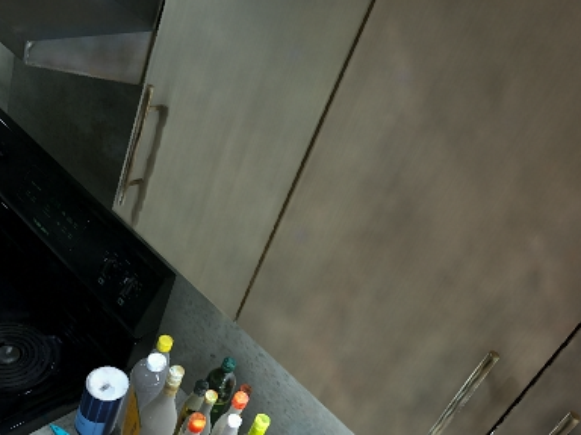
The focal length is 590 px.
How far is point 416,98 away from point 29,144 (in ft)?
3.898

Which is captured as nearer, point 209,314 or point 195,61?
point 195,61

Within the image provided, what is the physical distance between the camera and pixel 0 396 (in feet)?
4.118

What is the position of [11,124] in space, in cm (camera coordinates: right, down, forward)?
(-71.8, -24.0, 155.8)

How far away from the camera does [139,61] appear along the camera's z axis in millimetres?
872

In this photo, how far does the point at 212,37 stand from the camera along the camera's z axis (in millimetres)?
791

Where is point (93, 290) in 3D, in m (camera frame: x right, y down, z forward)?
(-0.459, 0.171, 1.398)

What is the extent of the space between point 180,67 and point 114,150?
2.179 ft

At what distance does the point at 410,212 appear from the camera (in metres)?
0.666

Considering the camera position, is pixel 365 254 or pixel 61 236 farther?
pixel 61 236

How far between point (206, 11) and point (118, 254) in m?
0.726

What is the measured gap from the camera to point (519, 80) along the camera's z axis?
56.3 centimetres

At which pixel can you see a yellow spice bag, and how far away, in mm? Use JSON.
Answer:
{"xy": [130, 411], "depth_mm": 1247}

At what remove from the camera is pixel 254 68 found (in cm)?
75.9

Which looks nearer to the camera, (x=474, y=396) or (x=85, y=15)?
(x=474, y=396)

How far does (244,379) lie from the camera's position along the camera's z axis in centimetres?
134.1

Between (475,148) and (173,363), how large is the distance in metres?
1.098

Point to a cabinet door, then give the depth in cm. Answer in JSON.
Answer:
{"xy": [262, 67], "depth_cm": 75.1}

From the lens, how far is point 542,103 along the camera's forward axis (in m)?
0.554
